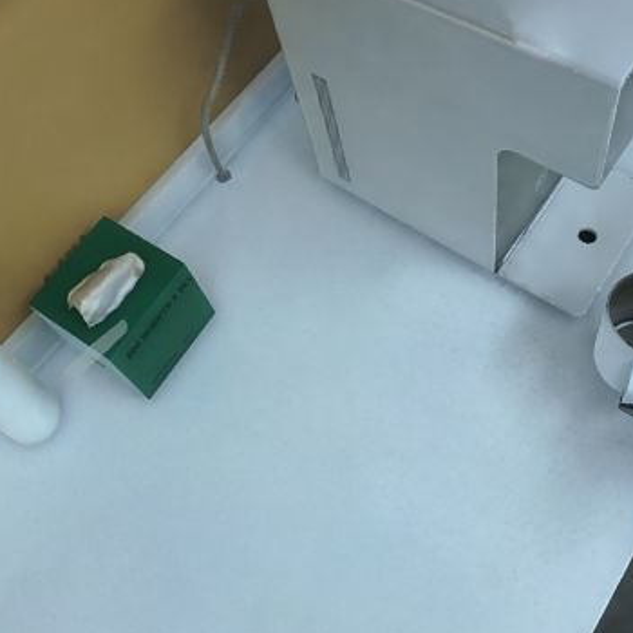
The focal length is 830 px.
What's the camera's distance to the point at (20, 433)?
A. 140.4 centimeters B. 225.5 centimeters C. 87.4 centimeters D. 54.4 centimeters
C
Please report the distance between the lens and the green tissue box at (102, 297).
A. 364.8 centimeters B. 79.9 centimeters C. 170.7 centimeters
B
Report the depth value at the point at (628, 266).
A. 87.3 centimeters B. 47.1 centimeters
A
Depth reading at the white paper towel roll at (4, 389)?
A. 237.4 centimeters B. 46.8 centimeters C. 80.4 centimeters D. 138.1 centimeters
C
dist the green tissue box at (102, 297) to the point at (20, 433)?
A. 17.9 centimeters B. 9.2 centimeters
A
